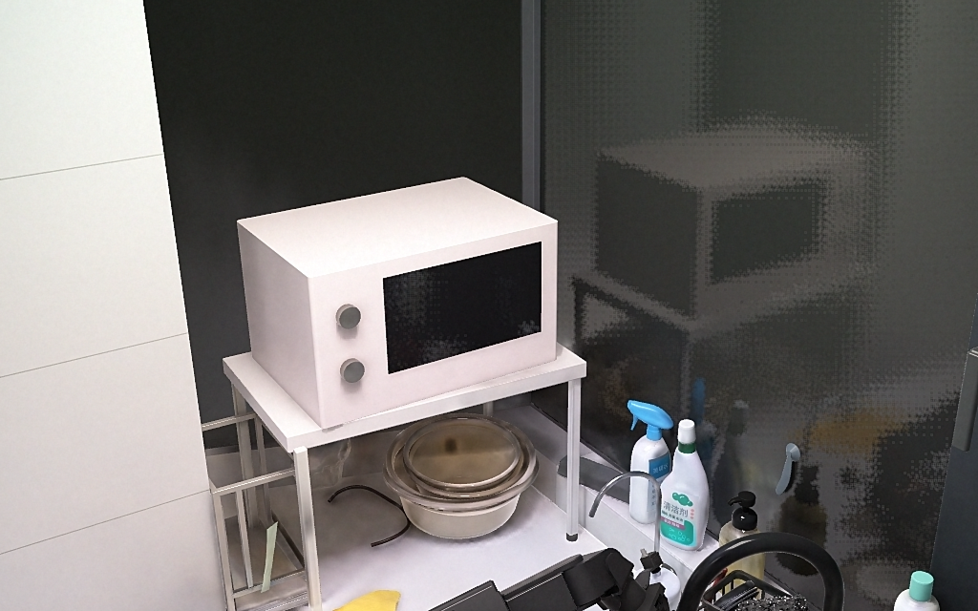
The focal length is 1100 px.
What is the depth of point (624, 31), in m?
1.991
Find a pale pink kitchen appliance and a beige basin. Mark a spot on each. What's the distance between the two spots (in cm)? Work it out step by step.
Pale pink kitchen appliance: pixel (429, 327), depth ≈ 192.7 cm
Beige basin: pixel (471, 447), depth ≈ 241.2 cm
Offset across the image ≈ 27.9 cm
Depth offset = 241.2 − 192.7 = 48.5 cm
Total distance = √(offset across the image² + depth offset²) = √(27.9² + 48.5²) = 56.0 cm
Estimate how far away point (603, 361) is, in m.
2.287
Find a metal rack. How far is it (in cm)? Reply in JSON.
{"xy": [219, 513], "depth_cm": 192.7}
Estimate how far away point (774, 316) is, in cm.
182.2
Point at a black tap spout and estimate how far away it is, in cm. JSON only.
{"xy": [831, 578], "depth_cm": 153.4}
